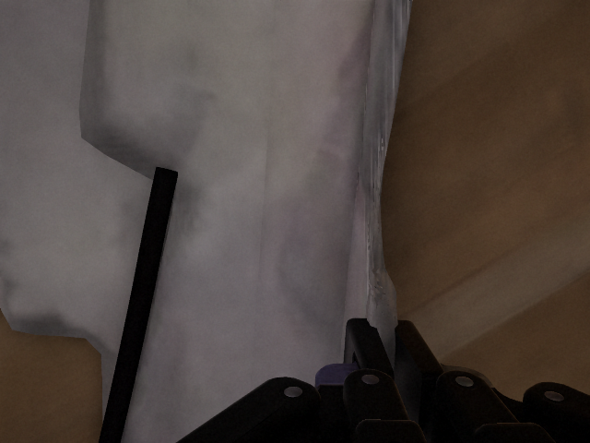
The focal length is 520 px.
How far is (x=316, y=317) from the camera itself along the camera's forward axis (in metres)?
0.21

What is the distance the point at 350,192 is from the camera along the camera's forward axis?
19.5 centimetres

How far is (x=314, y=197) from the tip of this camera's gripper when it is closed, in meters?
0.06

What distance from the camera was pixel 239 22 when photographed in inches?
7.64

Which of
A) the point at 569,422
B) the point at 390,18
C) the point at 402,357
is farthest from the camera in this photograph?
the point at 390,18

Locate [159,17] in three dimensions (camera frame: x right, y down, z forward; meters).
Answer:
(-0.051, -0.076, 0.193)

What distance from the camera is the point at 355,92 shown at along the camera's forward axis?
0.19 m

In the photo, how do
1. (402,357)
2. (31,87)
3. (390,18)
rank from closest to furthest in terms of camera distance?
1. (402,357)
2. (390,18)
3. (31,87)

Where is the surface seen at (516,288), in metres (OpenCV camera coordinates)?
(0.098, 0.030, 0.229)

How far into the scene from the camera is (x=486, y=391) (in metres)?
0.12

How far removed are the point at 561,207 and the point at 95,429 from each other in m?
0.23

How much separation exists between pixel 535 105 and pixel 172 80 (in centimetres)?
14.6

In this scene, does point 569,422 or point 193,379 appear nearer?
point 569,422

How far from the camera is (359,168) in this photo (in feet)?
0.63

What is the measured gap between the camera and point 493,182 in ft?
0.72

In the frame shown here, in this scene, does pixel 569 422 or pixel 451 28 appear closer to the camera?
pixel 569 422

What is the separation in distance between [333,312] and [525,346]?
96mm

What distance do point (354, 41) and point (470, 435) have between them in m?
0.14

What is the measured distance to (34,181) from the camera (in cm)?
20.7

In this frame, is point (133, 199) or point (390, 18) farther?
point (133, 199)

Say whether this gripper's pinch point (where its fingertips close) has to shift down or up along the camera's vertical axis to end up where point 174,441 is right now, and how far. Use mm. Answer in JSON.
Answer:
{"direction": "down", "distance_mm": 57}

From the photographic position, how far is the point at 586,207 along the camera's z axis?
0.22m

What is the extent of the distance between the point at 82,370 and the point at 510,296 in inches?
7.56

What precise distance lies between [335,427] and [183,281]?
0.12 m

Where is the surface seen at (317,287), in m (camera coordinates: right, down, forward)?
(0.009, 0.026, 0.206)

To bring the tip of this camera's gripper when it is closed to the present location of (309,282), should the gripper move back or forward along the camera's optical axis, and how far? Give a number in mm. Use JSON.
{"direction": "forward", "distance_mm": 42}

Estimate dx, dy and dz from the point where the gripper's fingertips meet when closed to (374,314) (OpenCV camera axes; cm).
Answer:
(-0.2, -1.2, -1.0)
